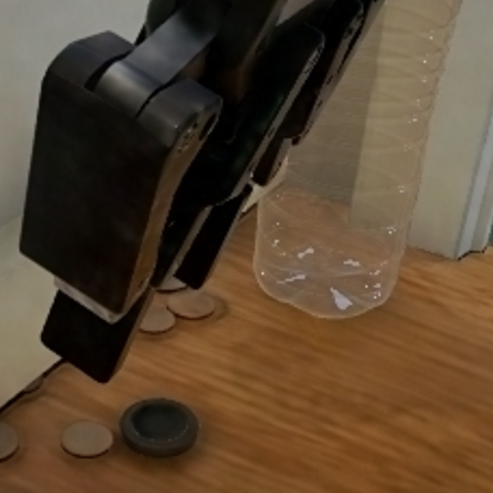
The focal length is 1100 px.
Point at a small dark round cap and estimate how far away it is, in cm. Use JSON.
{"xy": [148, 435], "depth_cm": 37.4}
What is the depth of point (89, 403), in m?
0.392
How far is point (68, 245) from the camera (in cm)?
22.3
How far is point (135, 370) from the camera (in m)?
0.411
